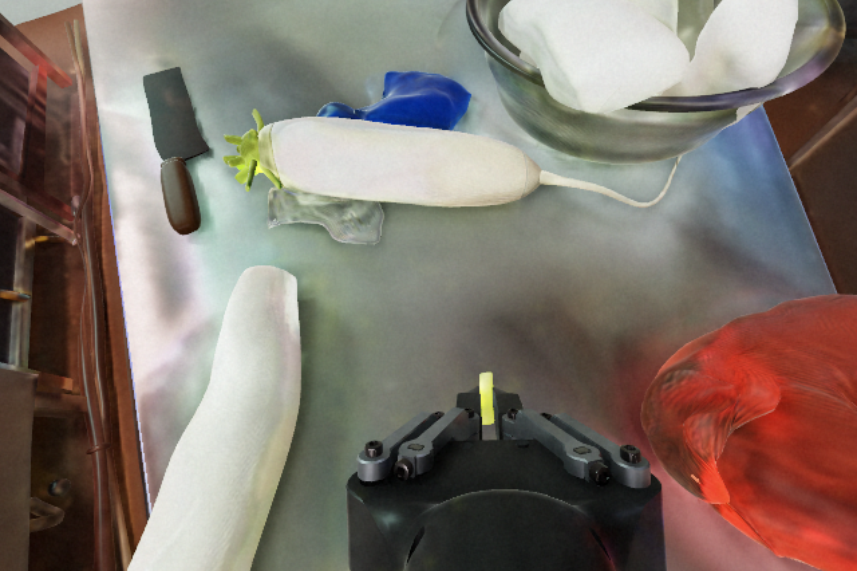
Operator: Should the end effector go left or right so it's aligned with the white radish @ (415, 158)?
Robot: Left.
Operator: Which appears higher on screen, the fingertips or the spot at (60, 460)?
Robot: The fingertips.
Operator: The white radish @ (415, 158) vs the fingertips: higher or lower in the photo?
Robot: Higher.
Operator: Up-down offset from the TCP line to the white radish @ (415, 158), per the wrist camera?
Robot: Up by 172mm.
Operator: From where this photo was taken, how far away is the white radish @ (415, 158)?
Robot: 296mm.
